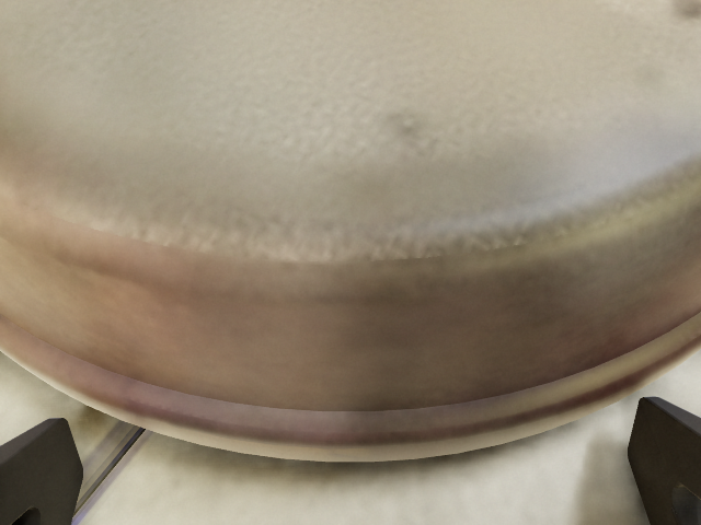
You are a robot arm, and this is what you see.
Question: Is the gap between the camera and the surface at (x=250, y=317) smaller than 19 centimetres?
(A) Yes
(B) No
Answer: (A)

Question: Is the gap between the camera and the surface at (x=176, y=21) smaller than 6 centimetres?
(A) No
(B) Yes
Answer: (A)

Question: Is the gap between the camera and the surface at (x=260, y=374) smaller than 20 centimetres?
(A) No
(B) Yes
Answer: (B)

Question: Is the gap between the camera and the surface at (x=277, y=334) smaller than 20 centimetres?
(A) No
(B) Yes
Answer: (B)

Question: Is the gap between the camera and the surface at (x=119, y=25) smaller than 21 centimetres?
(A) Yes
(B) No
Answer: (A)

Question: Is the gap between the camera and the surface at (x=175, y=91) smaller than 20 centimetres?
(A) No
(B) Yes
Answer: (B)

